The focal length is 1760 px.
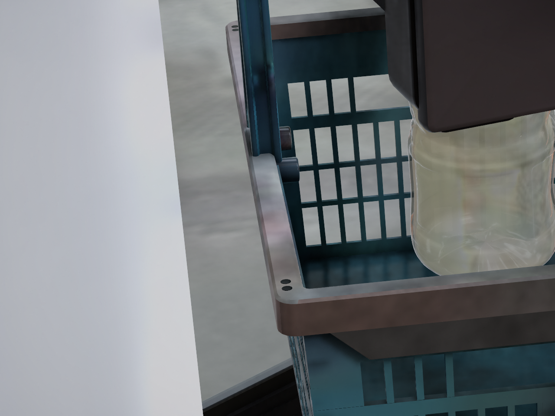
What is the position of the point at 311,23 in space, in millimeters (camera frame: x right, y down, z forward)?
(16, -88, 843)

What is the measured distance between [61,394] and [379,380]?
0.231 metres

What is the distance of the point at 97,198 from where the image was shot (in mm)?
553

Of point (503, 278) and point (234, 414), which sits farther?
point (234, 414)

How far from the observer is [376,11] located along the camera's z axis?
0.846 metres

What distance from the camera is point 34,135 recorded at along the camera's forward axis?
53.8cm

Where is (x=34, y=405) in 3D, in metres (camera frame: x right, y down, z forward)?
(-0.079, 0.064, 0.574)

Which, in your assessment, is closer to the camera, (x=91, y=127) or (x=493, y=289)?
(x=91, y=127)

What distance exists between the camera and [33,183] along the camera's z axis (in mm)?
544

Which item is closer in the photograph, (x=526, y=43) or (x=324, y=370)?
(x=526, y=43)

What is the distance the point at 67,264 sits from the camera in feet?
1.832

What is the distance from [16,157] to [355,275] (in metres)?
0.353

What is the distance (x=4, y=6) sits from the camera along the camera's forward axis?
520mm

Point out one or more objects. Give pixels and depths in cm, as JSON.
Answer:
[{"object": "blue basket", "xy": [392, 359], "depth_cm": 79.1}]

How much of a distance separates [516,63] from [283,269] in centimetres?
14.6

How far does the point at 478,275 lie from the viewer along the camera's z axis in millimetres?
589

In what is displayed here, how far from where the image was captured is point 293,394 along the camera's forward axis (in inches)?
50.94

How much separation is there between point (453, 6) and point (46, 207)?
0.494 ft
